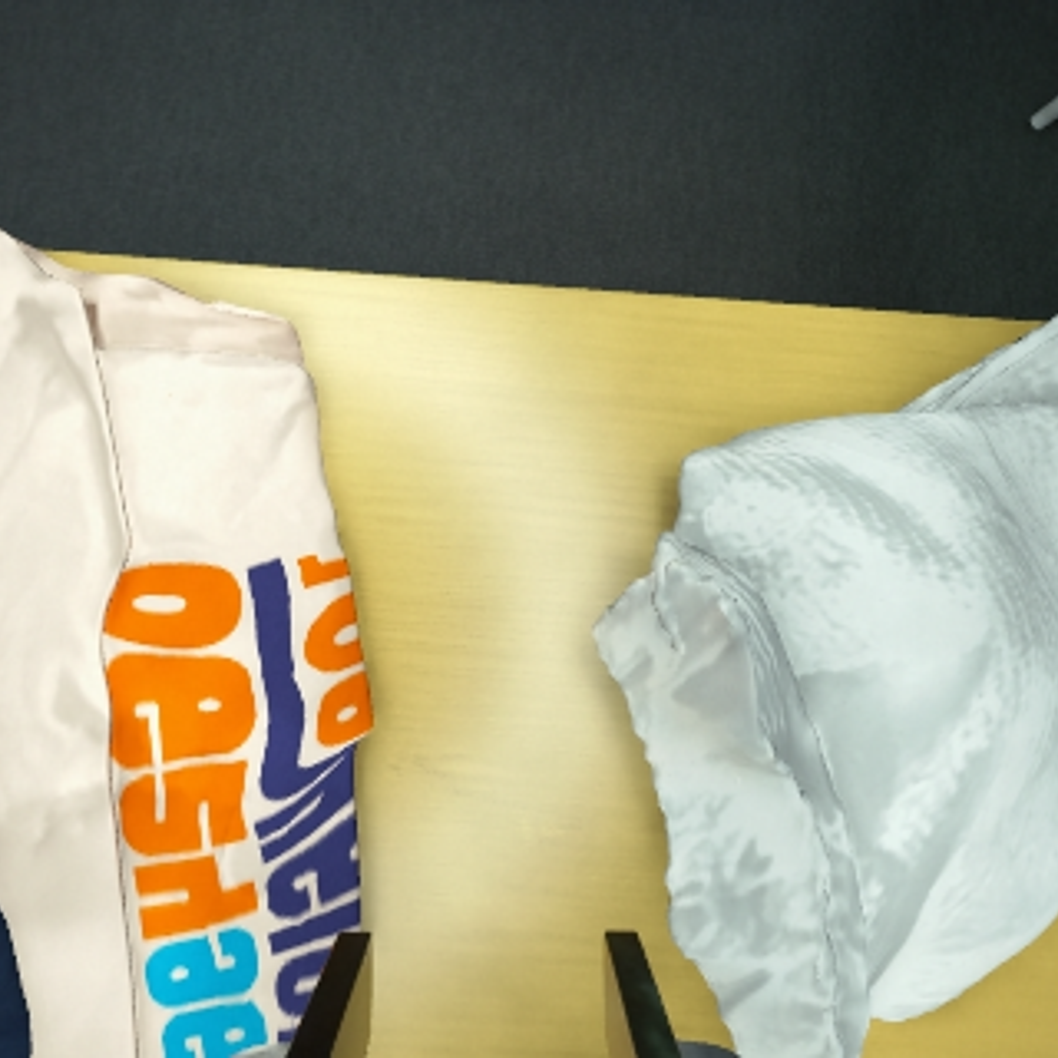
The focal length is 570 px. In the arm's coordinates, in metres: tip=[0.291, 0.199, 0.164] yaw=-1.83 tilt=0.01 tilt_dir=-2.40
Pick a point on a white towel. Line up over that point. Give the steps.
White towel: at (881, 692)
Where the gripper would land: (492, 781)
Offset right in the image ≈ 0.130 m
Offset up in the image ≈ 0.046 m
Image right, in the arm's axes = (cos(yaw), sin(yaw)) = (cos(-1.83), sin(-1.83)) = (-0.256, -0.967)
Image up, in the arm's axes = (-sin(yaw), cos(yaw)) = (0.967, -0.256)
Move = offset right × image right + offset up × image up = 0.130 × (-0.256, -0.967) + 0.046 × (0.967, -0.256) = (0.011, -0.137) m
Goal = tip + move = (0.291, 0.199) + (0.011, -0.137) = (0.302, 0.062) m
Distance to move = √(0.011² + (-0.137)²) = 0.137 m
Lined up to begin with (within 0.02 m)? 0.137 ≥ 0.02, so no
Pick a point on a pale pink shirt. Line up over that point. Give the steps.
Pale pink shirt: at (143, 818)
Where the gripper would land: (492, 781)
Offset right in the image ≈ -0.134 m
Offset up in the image ≈ -0.009 m
Image right, in the arm's axes = (cos(yaw), sin(yaw)) = (cos(-1.83), sin(-1.83)) = (-0.256, -0.967)
Image up, in the arm's axes = (-sin(yaw), cos(yaw)) = (0.967, -0.256)
Move = offset right × image right + offset up × image up = -0.134 × (-0.256, -0.967) + (-0.009) × (0.967, -0.256) = (0.026, 0.132) m
Goal = tip + move = (0.291, 0.199) + (0.026, 0.132) = (0.317, 0.331) m
Distance to move = √(0.026² + 0.132²) = 0.135 m
Lined up to begin with (within 0.02 m)? 0.135 ≥ 0.02, so no
